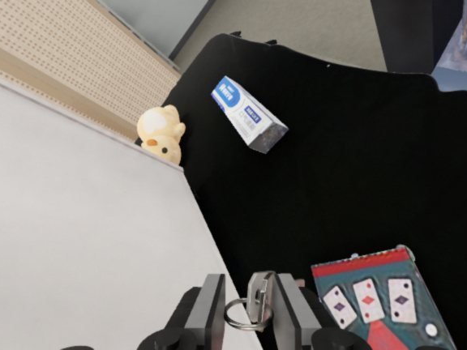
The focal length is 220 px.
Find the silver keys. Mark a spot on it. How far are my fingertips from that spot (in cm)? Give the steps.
Where the fingertips would meet: pixel (249, 307), depth ≈ 8.3 cm
Silver keys: pixel (263, 305), depth ≈ 8.5 cm
Ahead = object depth − fingertip depth = 8.5 − 8.3 = 0.2 cm
Right of the fingertips ≈ 0.6 cm
Down from the fingertips ≈ 0.1 cm
Distance = √(ahead² + right² + down²) = √(0.2² + 0.6² + 0.1²) = 0.6 cm
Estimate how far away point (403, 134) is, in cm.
26.9
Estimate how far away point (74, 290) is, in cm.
14.2
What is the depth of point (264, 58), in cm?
51.5
